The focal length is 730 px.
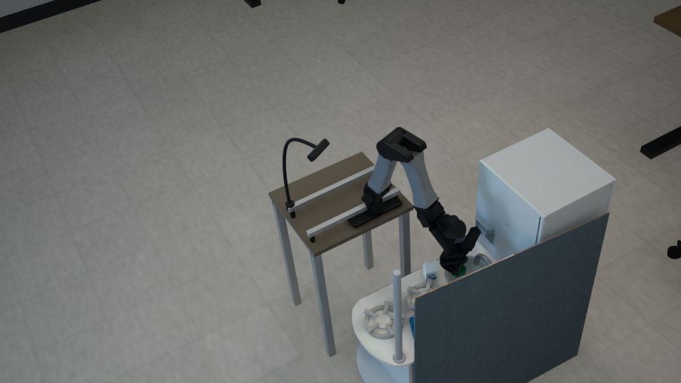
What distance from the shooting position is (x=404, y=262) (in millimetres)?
2766

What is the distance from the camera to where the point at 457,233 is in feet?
7.377

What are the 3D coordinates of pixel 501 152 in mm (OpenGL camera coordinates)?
(525, 127, -2382)

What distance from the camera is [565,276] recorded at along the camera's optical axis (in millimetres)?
2392

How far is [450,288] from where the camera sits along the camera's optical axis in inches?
83.15

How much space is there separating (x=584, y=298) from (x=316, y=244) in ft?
3.163

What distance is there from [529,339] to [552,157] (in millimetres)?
655

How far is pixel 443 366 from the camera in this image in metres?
2.363

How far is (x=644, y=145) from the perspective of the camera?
3578 millimetres

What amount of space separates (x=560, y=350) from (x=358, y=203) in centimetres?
94.3

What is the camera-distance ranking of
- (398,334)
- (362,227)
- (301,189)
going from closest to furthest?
1. (398,334)
2. (362,227)
3. (301,189)

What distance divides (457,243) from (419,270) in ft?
0.821

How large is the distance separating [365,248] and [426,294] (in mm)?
1050

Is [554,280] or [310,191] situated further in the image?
[310,191]

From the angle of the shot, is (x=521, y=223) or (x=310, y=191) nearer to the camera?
(x=521, y=223)

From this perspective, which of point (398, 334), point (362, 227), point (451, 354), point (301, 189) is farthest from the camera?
point (301, 189)

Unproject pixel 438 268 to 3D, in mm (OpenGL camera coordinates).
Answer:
(341, -267, -2534)

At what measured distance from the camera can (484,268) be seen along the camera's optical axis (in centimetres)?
213.4

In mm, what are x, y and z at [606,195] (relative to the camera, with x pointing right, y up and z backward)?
(832, -14, -2281)

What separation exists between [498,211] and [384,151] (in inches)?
18.09

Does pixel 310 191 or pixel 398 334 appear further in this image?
pixel 310 191

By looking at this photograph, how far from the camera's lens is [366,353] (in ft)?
8.469

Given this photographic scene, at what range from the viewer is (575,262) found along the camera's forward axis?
2368 millimetres
